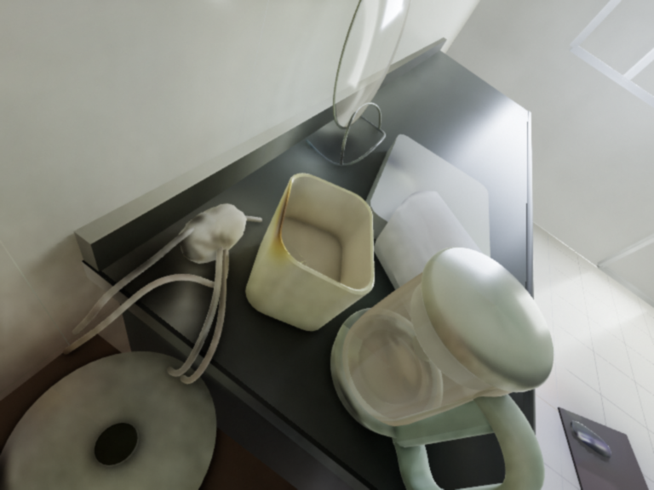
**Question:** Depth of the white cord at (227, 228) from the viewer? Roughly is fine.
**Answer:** 0.39m.

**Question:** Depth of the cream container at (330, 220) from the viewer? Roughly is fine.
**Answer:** 0.42m.

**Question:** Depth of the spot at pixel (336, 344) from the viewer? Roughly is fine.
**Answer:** 0.37m.

